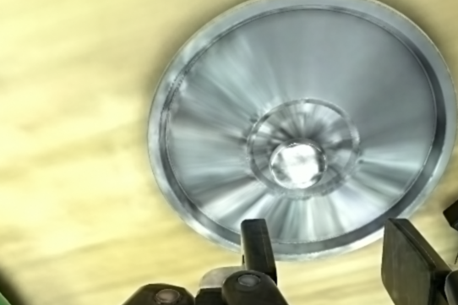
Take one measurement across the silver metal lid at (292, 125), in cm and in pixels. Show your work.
Actual size ~ 11.8 cm
Edges: (147, 125), (457, 125)
Size in the image = 457 - 147 = 310 px
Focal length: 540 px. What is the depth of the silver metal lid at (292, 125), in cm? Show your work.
Distance from the camera = focal length * actual size / size in the image = 540 * 11.8 / 310 = 20.6 cm
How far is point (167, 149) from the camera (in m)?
0.21
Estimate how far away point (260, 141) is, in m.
0.21
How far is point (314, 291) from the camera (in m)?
0.26
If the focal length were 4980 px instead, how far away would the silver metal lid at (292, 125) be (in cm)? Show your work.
Distance from the camera = focal length * actual size / size in the image = 4980 * 11.8 / 310 = 189.6 cm
